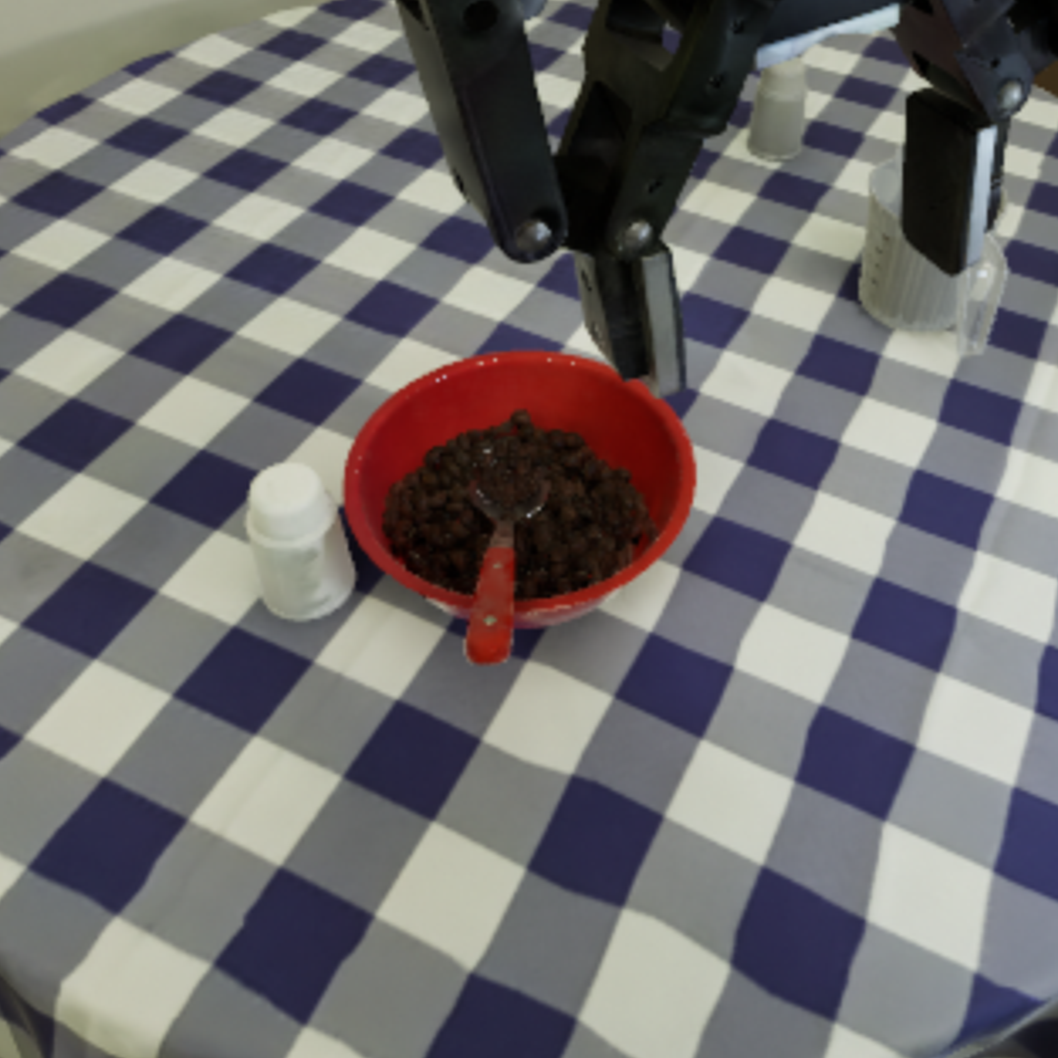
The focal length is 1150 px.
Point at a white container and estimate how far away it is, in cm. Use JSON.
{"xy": [282, 515], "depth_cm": 49.4}
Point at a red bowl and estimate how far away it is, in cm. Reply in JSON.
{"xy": [579, 397], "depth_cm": 60.1}
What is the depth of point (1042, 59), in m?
0.232
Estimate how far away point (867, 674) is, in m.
0.532
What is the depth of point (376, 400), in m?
0.643
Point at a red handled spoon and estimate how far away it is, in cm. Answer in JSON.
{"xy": [498, 576], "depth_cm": 47.8}
